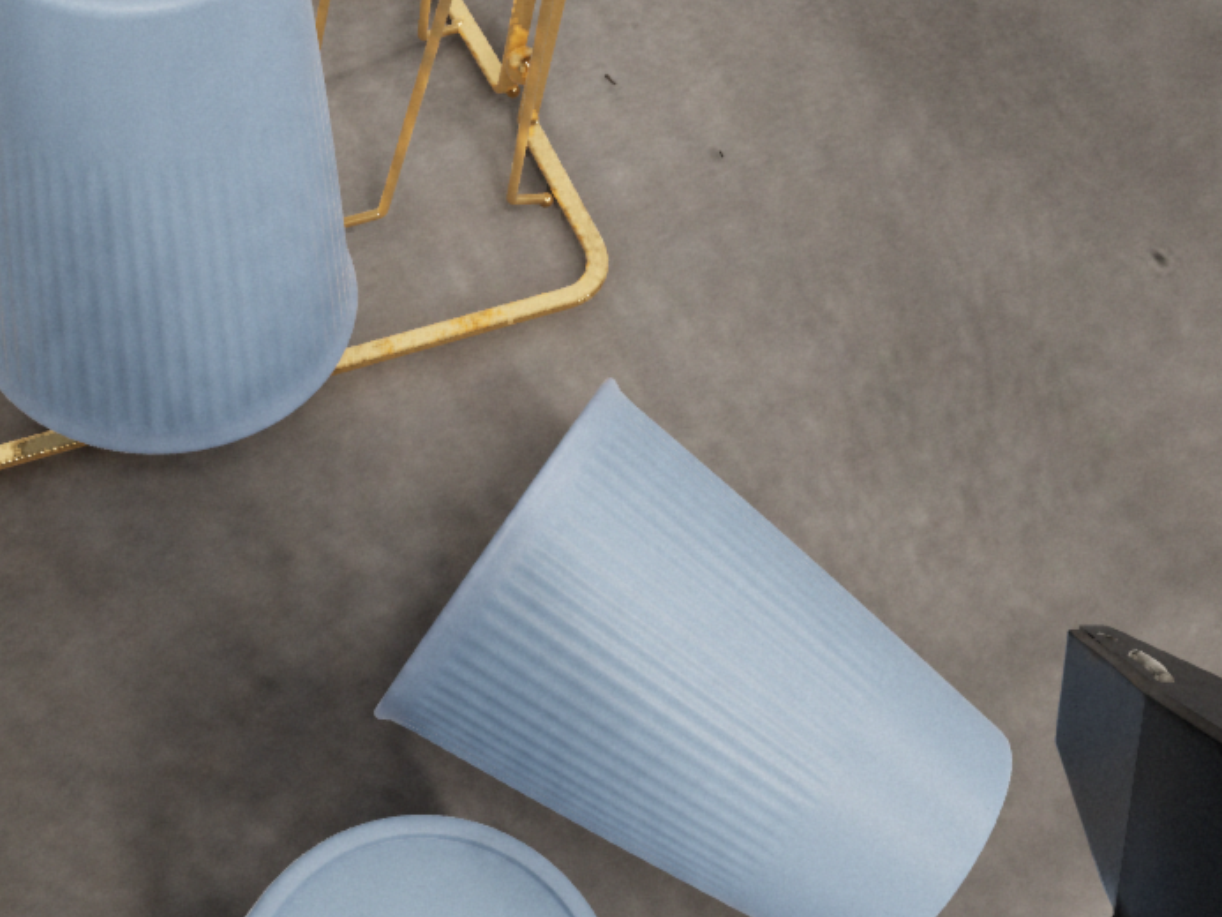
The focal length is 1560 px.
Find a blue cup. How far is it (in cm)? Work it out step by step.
Position in the image: (785, 790)
Edge pixels: (488, 543), (966, 878)
Size in pixels = sqrt((966 - 488)^2 + (878 - 543)^2) = 584 px
Actual size: about 10.7 cm
Distance = focal length * actual size / size in pixels = 1560 * 10.7 / 584 = 28.6 cm
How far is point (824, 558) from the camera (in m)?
0.38
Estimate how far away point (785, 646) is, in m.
0.29
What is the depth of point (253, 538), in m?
0.36
